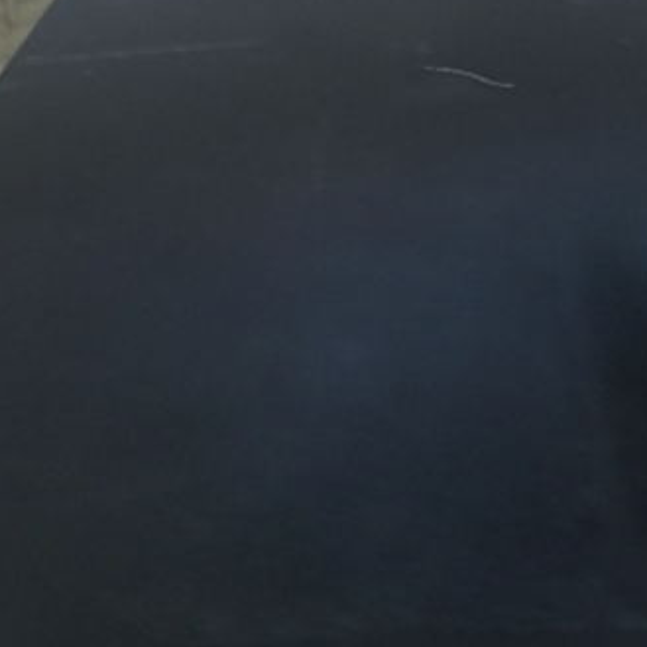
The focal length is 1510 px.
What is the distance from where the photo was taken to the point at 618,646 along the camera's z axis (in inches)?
12.38

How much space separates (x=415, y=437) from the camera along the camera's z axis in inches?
15.72

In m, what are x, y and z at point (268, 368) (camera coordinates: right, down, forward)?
(-0.016, 0.013, 0.443)

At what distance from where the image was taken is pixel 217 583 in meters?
0.35

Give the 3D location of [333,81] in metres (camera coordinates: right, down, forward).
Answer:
(0.005, -0.102, 0.660)

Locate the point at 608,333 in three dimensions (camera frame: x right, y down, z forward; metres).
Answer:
(0.083, 0.003, 0.437)

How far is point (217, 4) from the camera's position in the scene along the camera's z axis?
30.78 inches

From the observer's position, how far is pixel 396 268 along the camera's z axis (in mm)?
492

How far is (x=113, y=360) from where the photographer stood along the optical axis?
0.46m

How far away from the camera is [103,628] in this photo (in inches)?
13.54

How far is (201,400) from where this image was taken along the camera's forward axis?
1.414ft

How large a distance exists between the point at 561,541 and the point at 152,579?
97mm

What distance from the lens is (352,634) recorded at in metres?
0.33
